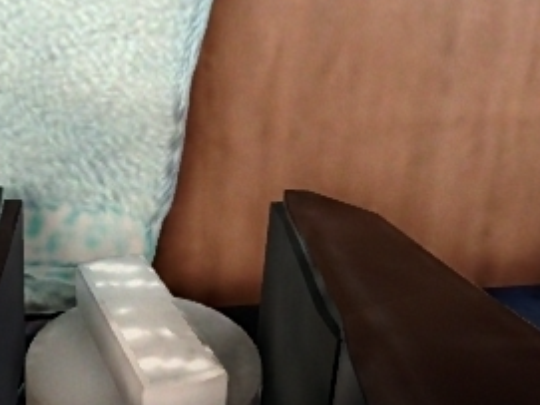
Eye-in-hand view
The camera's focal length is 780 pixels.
Along the viewing direction, how far away is the spot at (x=100, y=348)? Answer in cm. Answer: 8.8 centimetres
Let me know whether the spot at (x=331, y=238) is farther from the camera than 20 centimetres. (Y/N) Answer: N
which is nearer, the spot at (x=289, y=312) or the spot at (x=50, y=284) Answer: the spot at (x=289, y=312)
What's the depth of the spot at (x=142, y=70) in this frame? Answer in cm. Answer: 9.0 centimetres
Give me the depth of the spot at (x=240, y=76). Answer in cm. Answer: 10.3 centimetres
Tell me the distance between the camera and the spot at (x=204, y=54). Answer in cm. Answer: 10.1 centimetres
